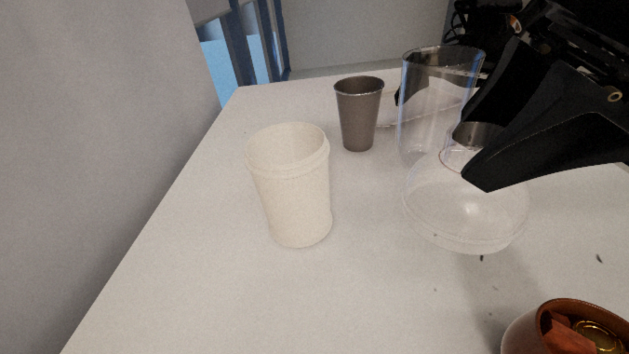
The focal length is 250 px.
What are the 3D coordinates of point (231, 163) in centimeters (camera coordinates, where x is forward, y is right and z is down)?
(52.3, -17.8, -2.9)

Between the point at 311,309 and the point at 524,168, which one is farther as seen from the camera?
the point at 311,309

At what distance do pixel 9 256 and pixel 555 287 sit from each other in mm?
598

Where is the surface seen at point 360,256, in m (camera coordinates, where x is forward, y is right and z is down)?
(0.332, 0.057, 0.101)

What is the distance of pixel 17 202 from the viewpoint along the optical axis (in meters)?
0.276

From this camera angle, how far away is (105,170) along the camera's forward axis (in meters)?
0.393

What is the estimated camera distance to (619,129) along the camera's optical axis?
0.403ft

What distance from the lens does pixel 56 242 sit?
1.037 ft

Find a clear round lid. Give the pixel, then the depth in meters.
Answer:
(500, 217), 0.169 meters

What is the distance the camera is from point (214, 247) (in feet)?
1.184

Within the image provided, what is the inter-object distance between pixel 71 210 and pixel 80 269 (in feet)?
0.287

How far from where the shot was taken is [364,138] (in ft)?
1.586

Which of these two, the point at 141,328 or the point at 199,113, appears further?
the point at 199,113

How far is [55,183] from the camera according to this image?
0.318 metres

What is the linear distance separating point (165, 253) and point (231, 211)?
4.39 inches

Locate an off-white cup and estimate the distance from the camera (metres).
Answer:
(272, 162), 0.358 metres

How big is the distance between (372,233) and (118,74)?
0.507m

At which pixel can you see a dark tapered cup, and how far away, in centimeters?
(362, 123), 45.9 centimeters

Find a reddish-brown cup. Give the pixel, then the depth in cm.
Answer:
(528,347), 19.2 cm

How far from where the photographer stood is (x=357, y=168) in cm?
47.2

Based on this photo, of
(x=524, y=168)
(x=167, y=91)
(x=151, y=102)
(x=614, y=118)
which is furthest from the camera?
(x=167, y=91)
